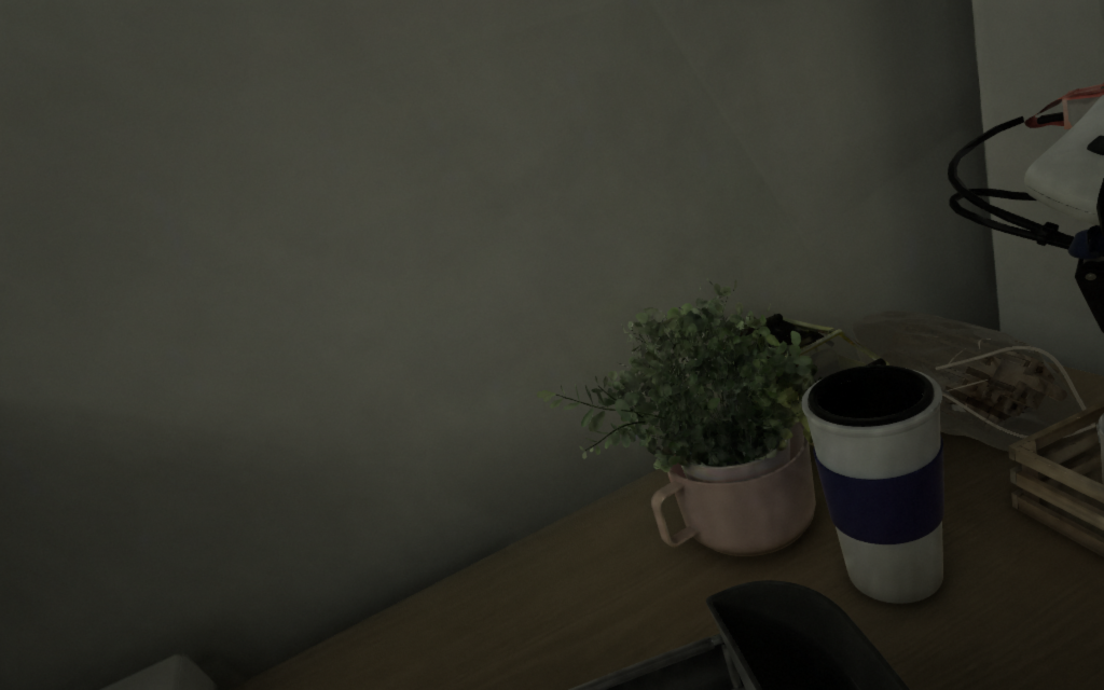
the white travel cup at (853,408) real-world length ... 17.4cm
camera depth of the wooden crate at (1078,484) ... 49.3cm
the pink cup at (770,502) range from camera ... 56.3cm
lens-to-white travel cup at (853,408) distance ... 52.4cm
